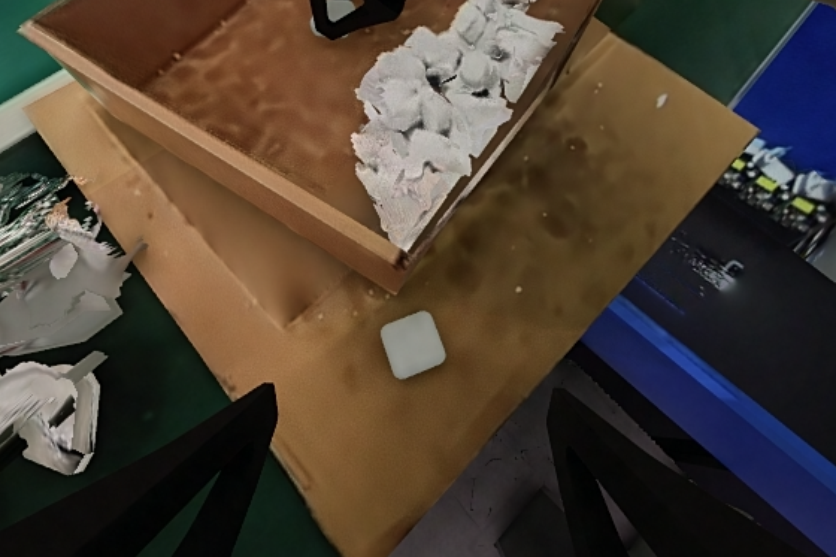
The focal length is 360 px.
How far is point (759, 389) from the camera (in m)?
0.457
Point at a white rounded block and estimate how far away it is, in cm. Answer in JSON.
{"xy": [418, 338], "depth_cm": 19.6}
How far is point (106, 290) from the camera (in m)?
0.192
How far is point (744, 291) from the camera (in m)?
0.501
